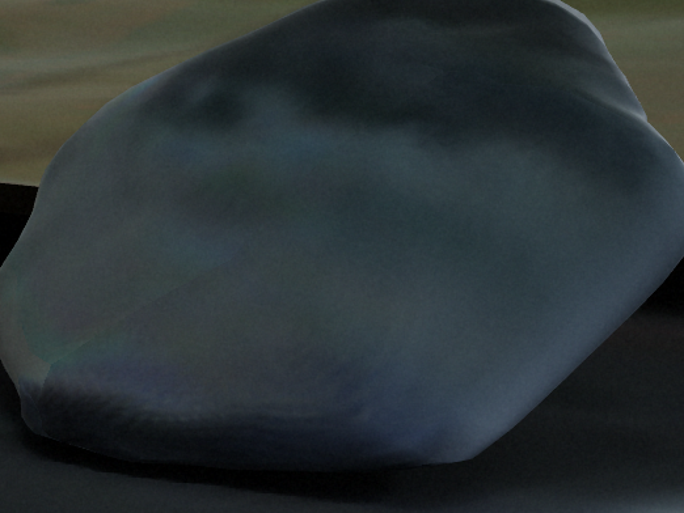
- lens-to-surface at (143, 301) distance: 0.50 meters.
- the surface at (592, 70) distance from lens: 0.51 meters.
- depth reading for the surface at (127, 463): 0.48 meters.
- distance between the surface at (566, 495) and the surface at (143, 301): 0.07 meters.
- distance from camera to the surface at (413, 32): 0.53 meters.
